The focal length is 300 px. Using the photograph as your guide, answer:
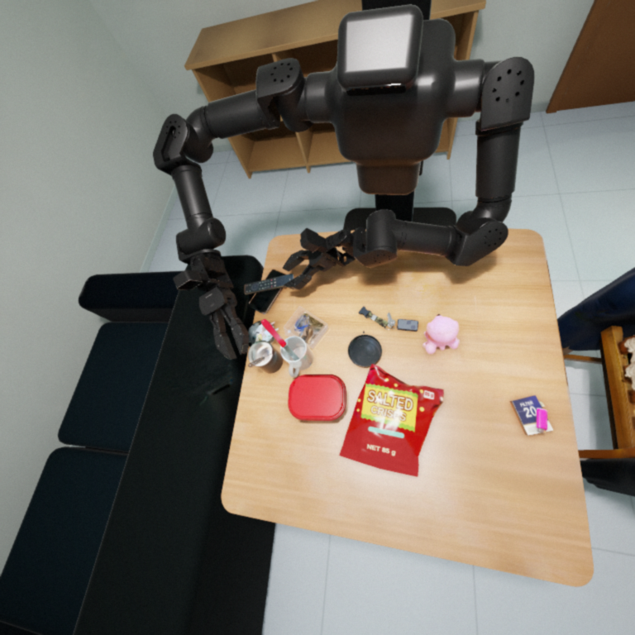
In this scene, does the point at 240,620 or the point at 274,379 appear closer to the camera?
the point at 274,379

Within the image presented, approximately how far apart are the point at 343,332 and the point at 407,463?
1.297 ft

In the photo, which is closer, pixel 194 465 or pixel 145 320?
pixel 194 465

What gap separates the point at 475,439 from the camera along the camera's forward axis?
75.6 centimetres

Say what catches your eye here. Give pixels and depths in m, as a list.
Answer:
- black tv remote (275,284): 1.042 m
- red snack bag (375,433): 0.776 m
- blue white box (518,405): 0.745 m

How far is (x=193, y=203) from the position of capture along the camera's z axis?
2.677 ft

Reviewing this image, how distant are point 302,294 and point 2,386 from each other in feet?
5.229

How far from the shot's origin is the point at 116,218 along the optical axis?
204.8 cm

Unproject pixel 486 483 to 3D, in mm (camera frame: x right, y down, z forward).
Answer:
(399, 391, 715)

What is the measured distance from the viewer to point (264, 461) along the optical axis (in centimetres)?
84.5

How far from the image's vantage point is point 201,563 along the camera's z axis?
848 millimetres

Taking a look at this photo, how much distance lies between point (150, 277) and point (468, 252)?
1.339 meters

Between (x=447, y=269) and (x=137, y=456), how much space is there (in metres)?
1.154

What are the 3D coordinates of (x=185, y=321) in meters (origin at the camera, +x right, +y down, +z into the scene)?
(-0.500, 0.014, 1.150)

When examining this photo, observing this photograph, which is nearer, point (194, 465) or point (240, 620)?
point (194, 465)

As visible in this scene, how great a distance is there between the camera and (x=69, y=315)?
1.768m

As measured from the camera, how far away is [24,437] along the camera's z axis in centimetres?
156.6

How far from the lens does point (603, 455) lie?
0.926 metres
